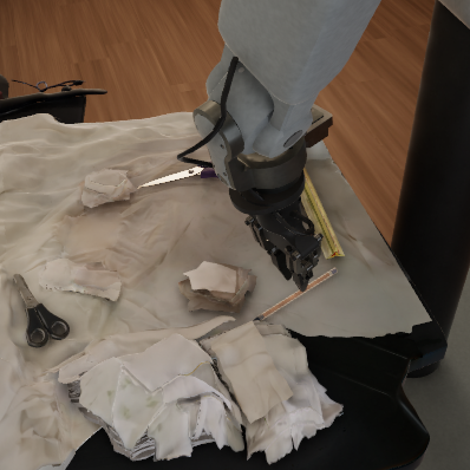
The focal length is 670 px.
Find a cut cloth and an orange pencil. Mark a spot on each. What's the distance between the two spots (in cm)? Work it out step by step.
Cut cloth: at (105, 288), depth: about 89.9 cm
Orange pencil: at (263, 314), depth: about 84.0 cm
Difference in the image plane: about 20.4 cm
Depth difference = 89.9 - 84.0 = 5.9 cm
Total distance = sqrt(difference in the image plane^2 + depth difference^2) = sqrt(20.4^2 + 5.9^2) = 21.2 cm
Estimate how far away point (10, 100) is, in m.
1.44
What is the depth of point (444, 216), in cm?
101.0
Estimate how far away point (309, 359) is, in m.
0.80
